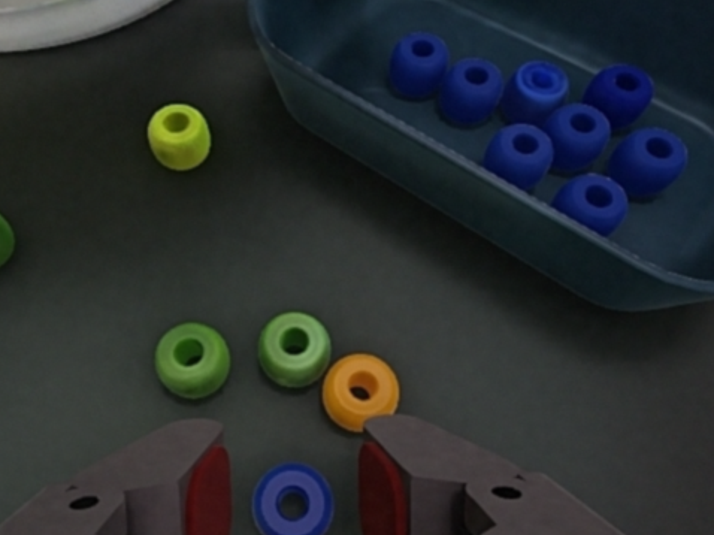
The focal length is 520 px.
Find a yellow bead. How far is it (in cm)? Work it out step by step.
Position in the image: (175, 150)
Opposite edges: (171, 104), (187, 168)
Size in the image = √((187 − 171)² + (168 − 104)²) = 66 px
Physical size ≈ 3.0 cm
Distance from the camera = focal length × physical size ÷ size in the image = 520 × 3.0 ÷ 66 = 23.6 cm
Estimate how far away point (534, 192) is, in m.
0.244
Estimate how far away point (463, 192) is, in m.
0.203
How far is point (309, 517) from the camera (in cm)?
17.4
